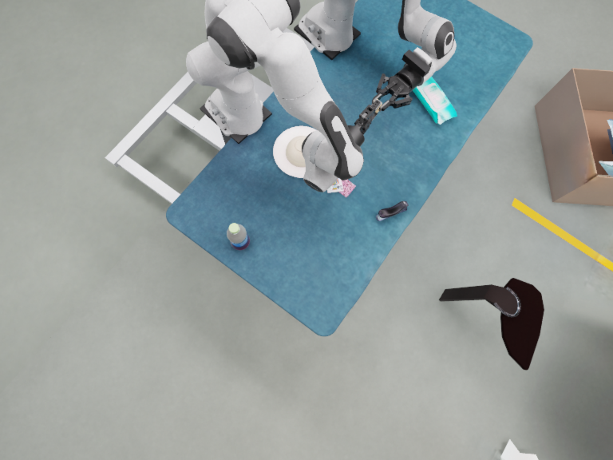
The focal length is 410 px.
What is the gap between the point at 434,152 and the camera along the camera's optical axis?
4.850ft

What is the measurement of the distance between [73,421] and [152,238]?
0.901 m

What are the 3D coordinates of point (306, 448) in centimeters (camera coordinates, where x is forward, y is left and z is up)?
(184.1, 0.2, -99.0)

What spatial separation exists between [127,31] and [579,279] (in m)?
2.906

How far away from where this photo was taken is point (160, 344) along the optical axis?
194.7 cm

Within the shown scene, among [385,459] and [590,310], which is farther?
[590,310]

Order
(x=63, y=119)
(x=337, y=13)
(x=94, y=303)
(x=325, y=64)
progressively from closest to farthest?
1. (x=337, y=13)
2. (x=325, y=64)
3. (x=94, y=303)
4. (x=63, y=119)

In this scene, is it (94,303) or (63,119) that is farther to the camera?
(63,119)

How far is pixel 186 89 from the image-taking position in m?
2.151

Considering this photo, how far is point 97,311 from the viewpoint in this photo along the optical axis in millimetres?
1981

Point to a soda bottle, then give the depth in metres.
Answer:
[243,239], 1.258 metres

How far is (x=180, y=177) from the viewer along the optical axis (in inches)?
86.24

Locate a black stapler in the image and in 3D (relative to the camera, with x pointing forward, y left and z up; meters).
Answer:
[391,211], at (1.357, -0.284, 0.063)

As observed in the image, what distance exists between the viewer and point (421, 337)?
1995mm

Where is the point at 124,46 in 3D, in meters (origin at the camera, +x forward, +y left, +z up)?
(2.412, 1.079, 1.089)

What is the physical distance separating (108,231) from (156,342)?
0.625 metres

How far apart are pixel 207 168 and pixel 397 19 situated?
3.201ft

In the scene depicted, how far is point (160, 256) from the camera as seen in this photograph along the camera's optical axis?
2.066 metres

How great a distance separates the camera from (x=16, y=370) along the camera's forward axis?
1895 millimetres
